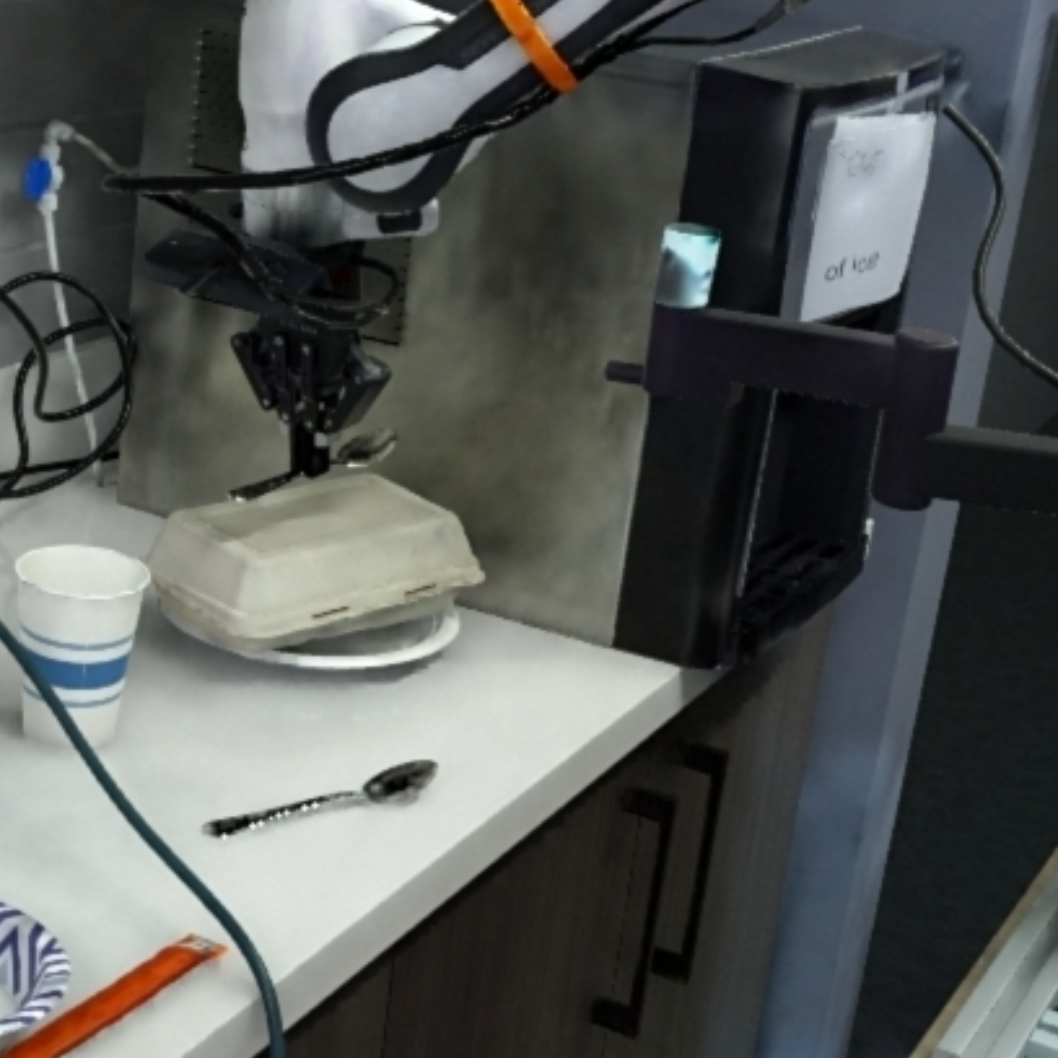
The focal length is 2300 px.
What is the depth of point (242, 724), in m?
1.561
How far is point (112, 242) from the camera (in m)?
2.023
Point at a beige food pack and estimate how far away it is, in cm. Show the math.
Position in the image: (421, 553)
Opposite edges: (158, 594), (464, 531)
Size in pixels = √((464 - 158)² + (594 - 531)²) = 312 px
Actual size ≈ 23.0 cm
Depth = focal length × actual size / size in pixels = 2300 × 23.0 / 312 = 169.6 cm
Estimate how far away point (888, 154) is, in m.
1.731
